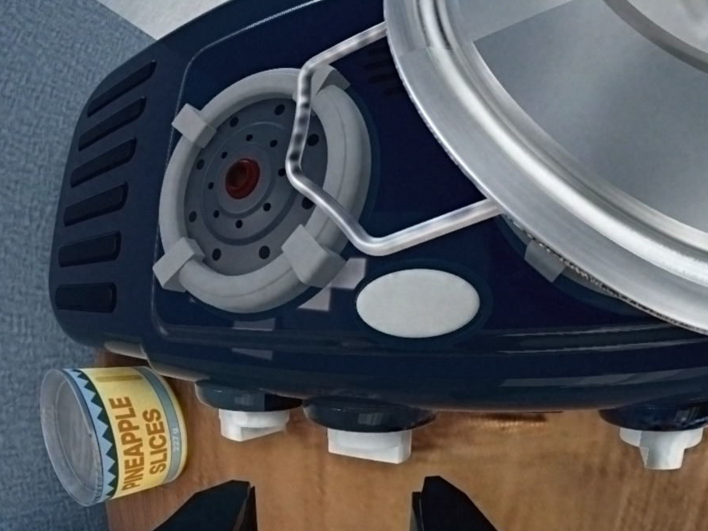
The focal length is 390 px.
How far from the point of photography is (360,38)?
0.180 ft

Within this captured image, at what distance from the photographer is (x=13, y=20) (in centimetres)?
14.9

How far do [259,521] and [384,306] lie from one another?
0.439 feet

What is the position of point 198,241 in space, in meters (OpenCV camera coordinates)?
(-0.051, -0.008, 0.121)

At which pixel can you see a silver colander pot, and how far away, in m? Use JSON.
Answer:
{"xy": [411, 233], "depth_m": 0.048}

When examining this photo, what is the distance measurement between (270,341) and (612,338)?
0.09 meters

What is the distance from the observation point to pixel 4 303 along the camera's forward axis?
6.64 inches

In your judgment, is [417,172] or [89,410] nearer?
[417,172]

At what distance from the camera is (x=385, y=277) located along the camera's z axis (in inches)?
3.59

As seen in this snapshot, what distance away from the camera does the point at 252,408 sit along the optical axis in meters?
0.12

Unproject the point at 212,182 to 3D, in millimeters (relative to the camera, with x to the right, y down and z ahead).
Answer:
(-46, -27, 120)

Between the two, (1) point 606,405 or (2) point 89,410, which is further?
(2) point 89,410

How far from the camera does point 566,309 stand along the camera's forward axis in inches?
3.03

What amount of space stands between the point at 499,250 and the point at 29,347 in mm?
265

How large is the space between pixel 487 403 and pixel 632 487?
3.04 inches

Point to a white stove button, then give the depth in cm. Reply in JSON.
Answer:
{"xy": [408, 304], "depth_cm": 8.8}

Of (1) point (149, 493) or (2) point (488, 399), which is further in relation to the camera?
(1) point (149, 493)

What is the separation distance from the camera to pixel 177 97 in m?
0.15

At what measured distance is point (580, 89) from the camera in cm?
3.8
